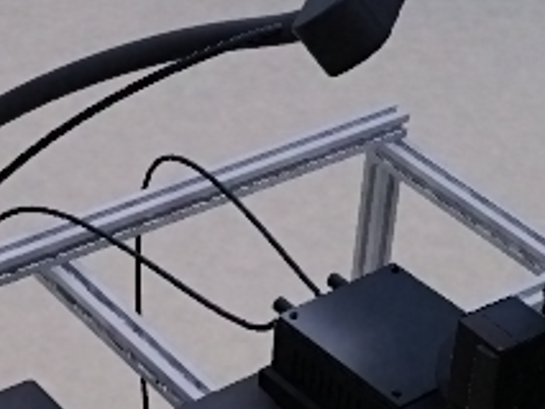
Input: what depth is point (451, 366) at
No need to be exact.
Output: 91 cm.
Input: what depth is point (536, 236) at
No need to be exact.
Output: 129 cm.
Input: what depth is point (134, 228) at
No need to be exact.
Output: 124 cm.
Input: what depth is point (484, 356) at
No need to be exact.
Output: 88 cm.
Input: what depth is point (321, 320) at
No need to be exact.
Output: 102 cm.
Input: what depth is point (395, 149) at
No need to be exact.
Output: 136 cm.
